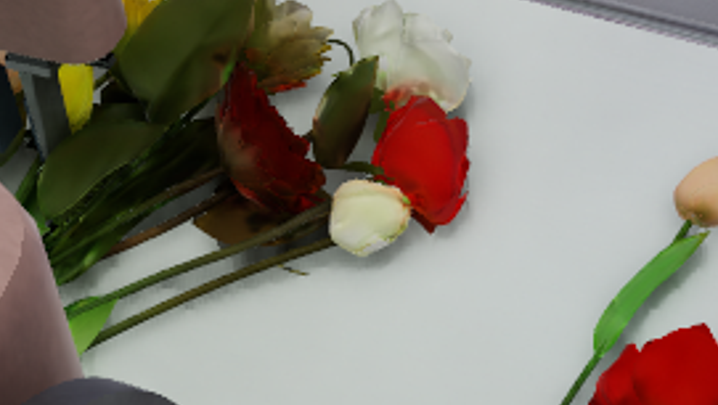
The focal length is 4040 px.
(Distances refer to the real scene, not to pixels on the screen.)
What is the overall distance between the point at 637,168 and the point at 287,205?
0.576 feet

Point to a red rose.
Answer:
(642, 390)

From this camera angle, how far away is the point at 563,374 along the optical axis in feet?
6.309

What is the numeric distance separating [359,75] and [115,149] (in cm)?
12.9

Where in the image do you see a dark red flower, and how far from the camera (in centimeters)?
(274, 191), 200.9 centimeters

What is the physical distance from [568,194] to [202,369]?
0.204 metres

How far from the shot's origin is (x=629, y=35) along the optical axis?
6.849 ft

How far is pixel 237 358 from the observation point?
1968mm

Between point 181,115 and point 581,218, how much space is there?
208 millimetres

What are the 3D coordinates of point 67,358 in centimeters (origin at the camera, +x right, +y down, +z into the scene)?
(-9.0, 4.8, 125.2)

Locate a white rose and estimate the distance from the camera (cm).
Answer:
(409, 38), 205.6 cm

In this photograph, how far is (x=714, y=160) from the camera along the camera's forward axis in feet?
6.506

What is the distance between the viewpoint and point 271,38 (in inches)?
81.19

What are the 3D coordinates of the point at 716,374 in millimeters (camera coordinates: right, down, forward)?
(165, 79, 1856)

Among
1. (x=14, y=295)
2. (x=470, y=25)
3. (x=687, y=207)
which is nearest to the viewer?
(x=14, y=295)

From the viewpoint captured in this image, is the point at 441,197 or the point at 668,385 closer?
the point at 668,385

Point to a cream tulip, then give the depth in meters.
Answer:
(353,218), 1.981 meters

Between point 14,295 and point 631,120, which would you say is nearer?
point 14,295

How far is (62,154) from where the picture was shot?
2.024 meters

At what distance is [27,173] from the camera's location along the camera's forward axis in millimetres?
2049

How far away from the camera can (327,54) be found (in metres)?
2.117
